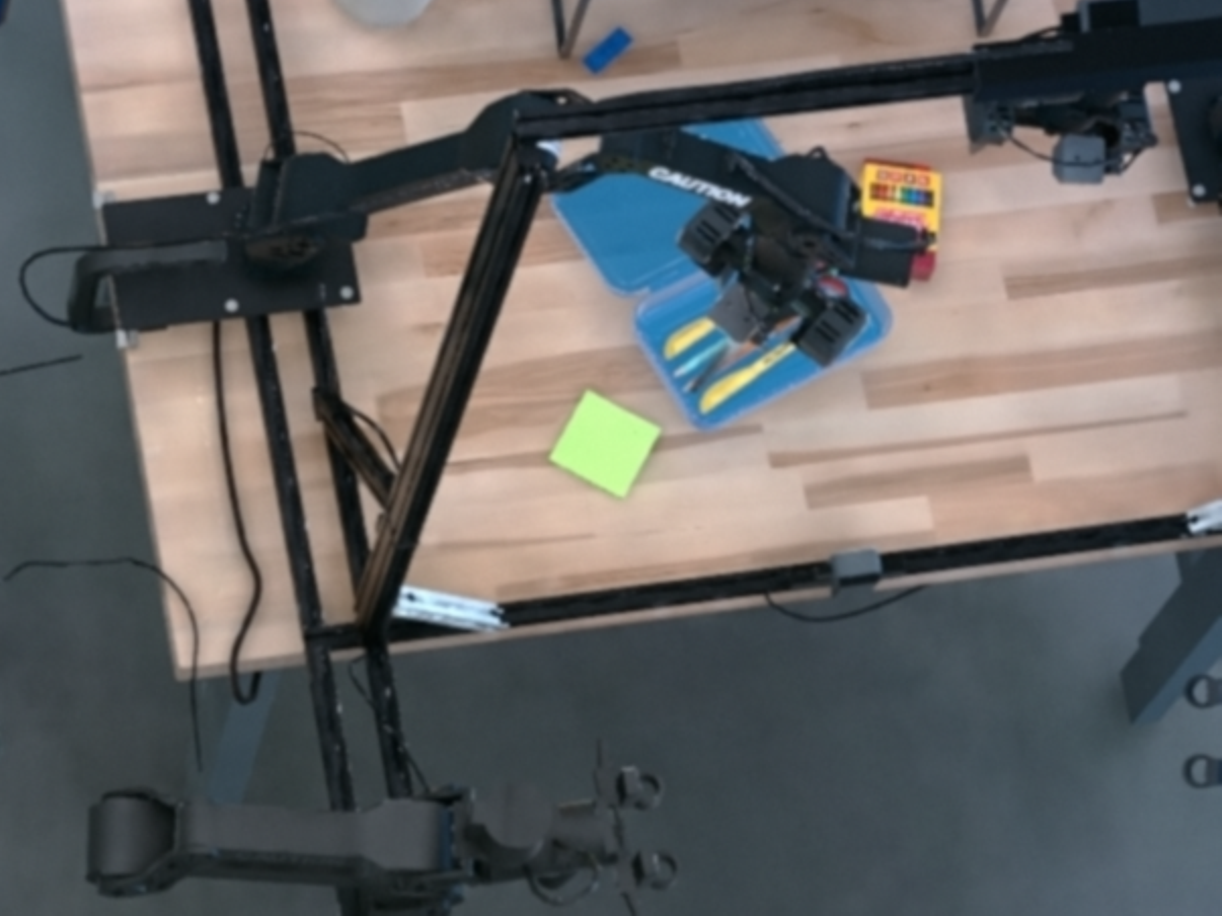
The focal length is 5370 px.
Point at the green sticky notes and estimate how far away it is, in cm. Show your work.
Pixel: (604, 450)
Opposite edges: (567, 425), (640, 464)
Size in pixels = √((640 − 567)² + (464 − 425)²) = 83 px
Real size ≈ 7.4 cm
Depth = focal length × real size ÷ size in pixels = 5370 × 7.4 ÷ 83 = 478.8 cm
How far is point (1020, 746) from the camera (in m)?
5.666
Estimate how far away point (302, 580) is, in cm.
473.7
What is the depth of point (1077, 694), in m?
5.695
